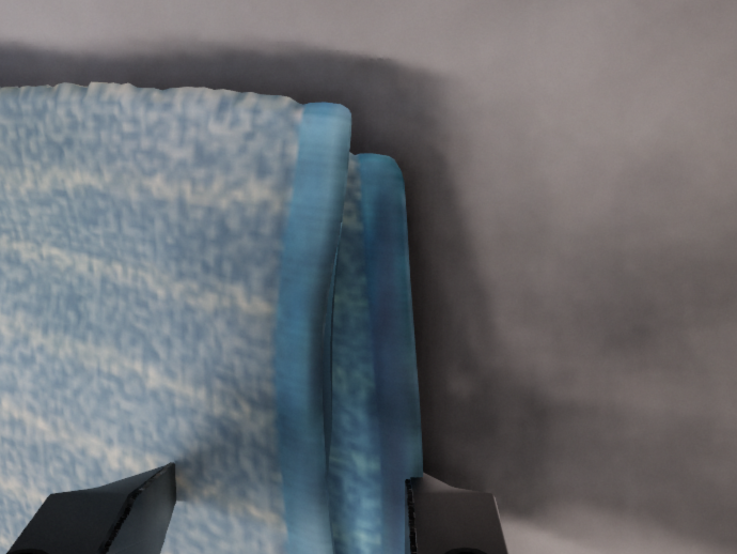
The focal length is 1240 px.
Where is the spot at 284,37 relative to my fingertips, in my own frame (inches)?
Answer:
left by 0.0 in, up by 2.8 in, forward by 0.3 in
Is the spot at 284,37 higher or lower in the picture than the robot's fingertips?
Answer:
higher
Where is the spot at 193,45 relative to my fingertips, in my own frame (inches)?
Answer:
left by 0.7 in, up by 2.7 in, forward by 0.7 in
